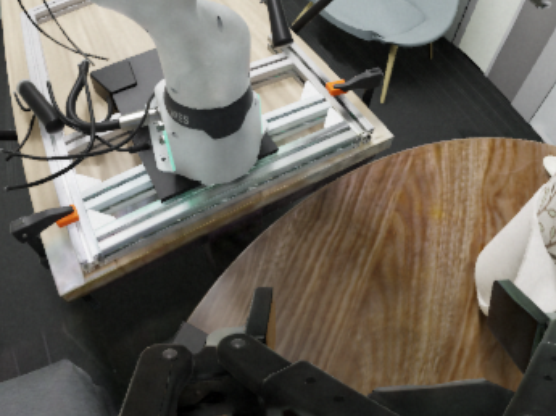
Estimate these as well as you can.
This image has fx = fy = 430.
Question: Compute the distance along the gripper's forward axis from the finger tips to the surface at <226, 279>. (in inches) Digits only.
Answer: 5.3

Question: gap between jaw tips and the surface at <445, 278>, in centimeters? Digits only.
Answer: 18.5

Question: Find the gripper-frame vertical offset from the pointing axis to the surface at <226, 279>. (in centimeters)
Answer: down 5.5

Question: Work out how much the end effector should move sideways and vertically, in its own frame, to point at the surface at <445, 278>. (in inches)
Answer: right 3.4, down 2.5

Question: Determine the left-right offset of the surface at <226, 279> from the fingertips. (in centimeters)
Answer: left 8.9

